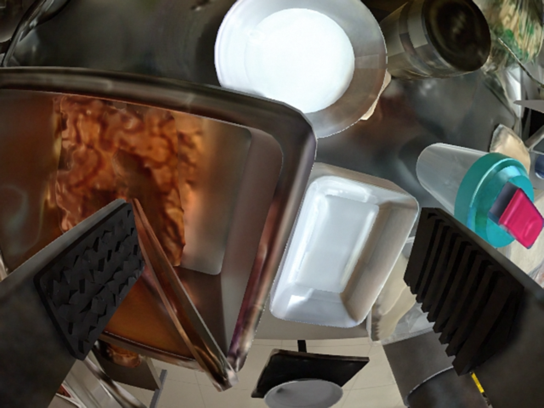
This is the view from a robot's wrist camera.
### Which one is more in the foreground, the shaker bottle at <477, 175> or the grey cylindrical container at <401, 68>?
The shaker bottle

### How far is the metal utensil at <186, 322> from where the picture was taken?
232 mm

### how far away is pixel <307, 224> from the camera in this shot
265 mm

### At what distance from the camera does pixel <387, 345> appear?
582 mm

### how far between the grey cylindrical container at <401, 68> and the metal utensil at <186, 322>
325 mm

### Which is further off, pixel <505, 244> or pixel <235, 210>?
Pixel <235, 210>

